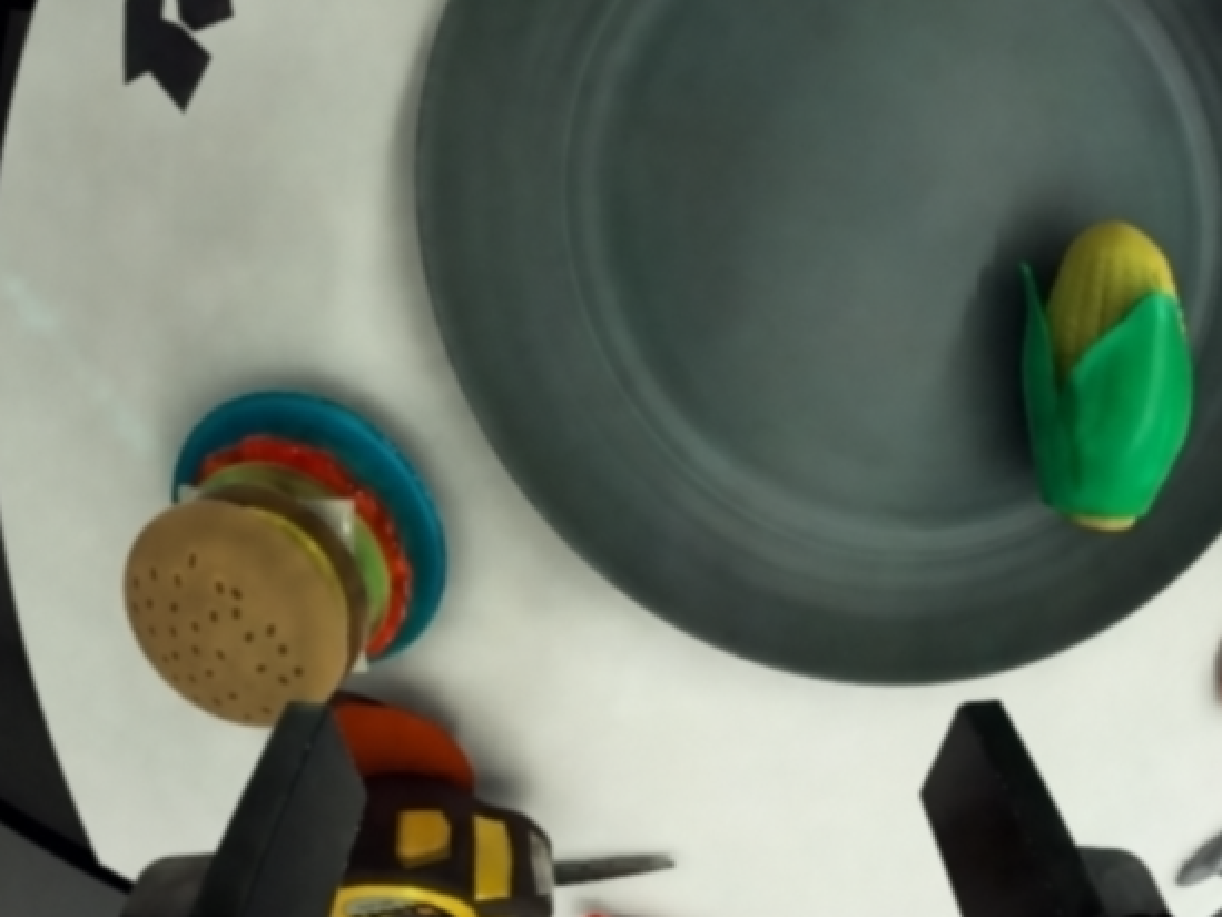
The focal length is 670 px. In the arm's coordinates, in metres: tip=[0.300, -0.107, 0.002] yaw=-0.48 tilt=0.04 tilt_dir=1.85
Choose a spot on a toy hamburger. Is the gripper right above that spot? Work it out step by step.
Toy hamburger: pixel (223, 613)
Where the gripper would land: (647, 473)
Gap right in the picture ≈ -0.096 m
Gap up in the picture ≈ -0.010 m
Picture right, in the arm's axes = (cos(yaw), sin(yaw)) = (cos(-0.48), sin(-0.48)) = (0.887, -0.462)
Picture up, in the arm's axes = (-sin(yaw), cos(yaw)) = (0.462, 0.887)
Move = gap right * picture right + gap up * picture up = -0.096 * (0.887, -0.462) + (-0.010) * (0.462, 0.887) = (-0.090, 0.035) m
Goal = tip + move = (0.300, -0.107) + (-0.090, 0.035) = (0.210, -0.072) m
Length of the move = sqrt((-0.090)^2 + 0.035^2) = 0.097 m
Lined up (within 0.02 m)? 0.097 >= 0.02, so no
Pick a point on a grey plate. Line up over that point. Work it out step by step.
Grey plate: pixel (728, 323)
Where the gripper would land: (647, 473)
Gap right in the picture ≈ 0.020 m
Gap up in the picture ≈ 0.039 m
Picture right, in the arm's axes = (cos(yaw), sin(yaw)) = (cos(-0.48), sin(-0.48)) = (0.887, -0.462)
Picture up, in the arm's axes = (-sin(yaw), cos(yaw)) = (0.462, 0.887)
Move = gap right * picture right + gap up * picture up = 0.020 * (0.887, -0.462) + 0.039 * (0.462, 0.887) = (0.036, 0.025) m
Goal = tip + move = (0.300, -0.107) + (0.036, 0.025) = (0.336, -0.082) m
Length of the move = sqrt(0.036^2 + 0.025^2) = 0.044 m
Lined up before the move (within 0.02 m)? 0.044 >= 0.02, so no
